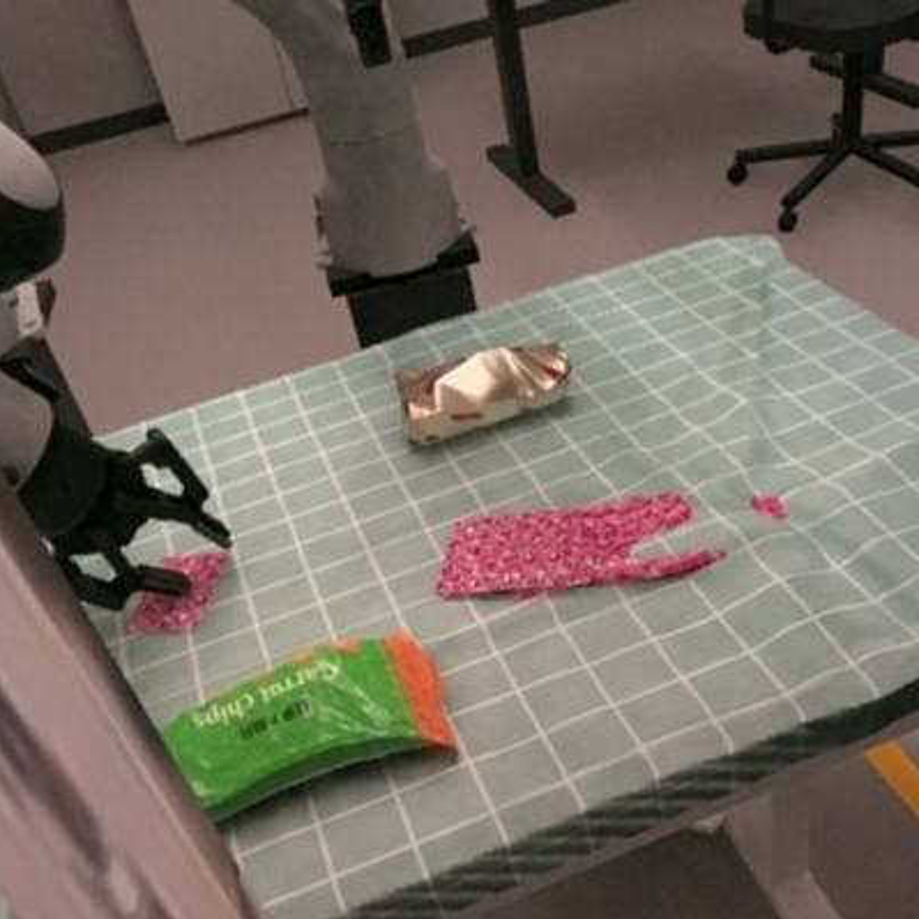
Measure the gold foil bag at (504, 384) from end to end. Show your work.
Actual span ≈ 15.0 cm
Endpoints: (400, 410), (570, 369)
Apparent span = √((570 - 400)² + (410 - 369)²) = 175 px
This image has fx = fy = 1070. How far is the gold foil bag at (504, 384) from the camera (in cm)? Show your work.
Depth = focal length × actual span / apparent span = 1070 × 15.0 / 175 = 91.7 cm
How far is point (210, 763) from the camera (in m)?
0.632
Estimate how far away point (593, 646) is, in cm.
71.3
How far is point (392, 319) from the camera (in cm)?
120.4
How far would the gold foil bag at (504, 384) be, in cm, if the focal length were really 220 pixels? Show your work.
Depth = focal length × actual span / apparent span = 220 × 15.0 / 175 = 18.9 cm
